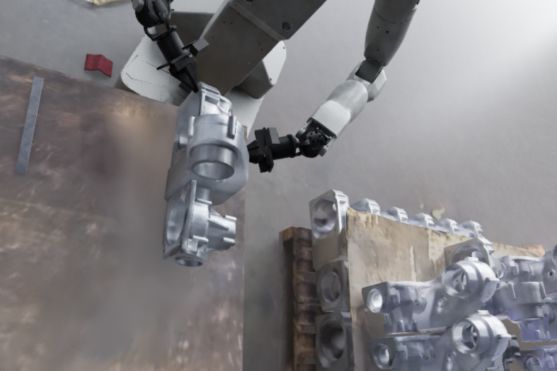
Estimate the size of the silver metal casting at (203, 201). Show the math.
Actual size ≈ 46.5 cm
Endpoints: (193, 266), (220, 93)
Size in pixels = √((220 - 193)² + (266 - 93)²) = 175 px
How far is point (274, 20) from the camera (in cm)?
130.8
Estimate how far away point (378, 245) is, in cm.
172.3
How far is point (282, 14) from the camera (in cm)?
128.6
